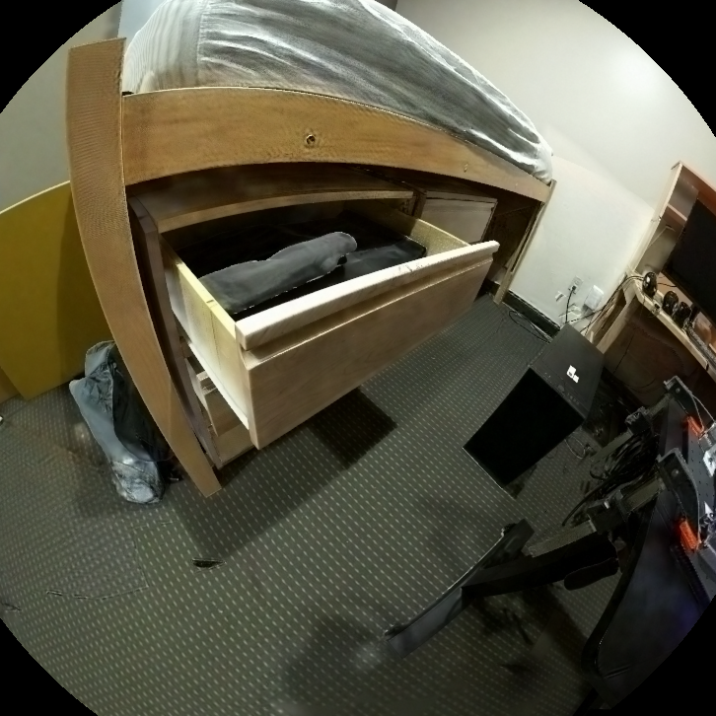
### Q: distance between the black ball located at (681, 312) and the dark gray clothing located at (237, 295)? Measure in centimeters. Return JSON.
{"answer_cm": 150.9}

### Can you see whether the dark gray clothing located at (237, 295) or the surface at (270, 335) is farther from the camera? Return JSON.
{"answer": "dark gray clothing located at (237, 295)"}

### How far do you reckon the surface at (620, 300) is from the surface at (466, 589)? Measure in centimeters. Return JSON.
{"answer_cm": 180.9}

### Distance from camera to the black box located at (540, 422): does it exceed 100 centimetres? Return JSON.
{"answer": false}

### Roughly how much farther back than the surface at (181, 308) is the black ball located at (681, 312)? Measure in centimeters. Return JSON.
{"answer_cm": 26.2}

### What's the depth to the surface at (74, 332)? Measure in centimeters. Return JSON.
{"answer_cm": 78.6}

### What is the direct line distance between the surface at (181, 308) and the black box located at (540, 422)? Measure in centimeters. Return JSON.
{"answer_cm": 95.7}

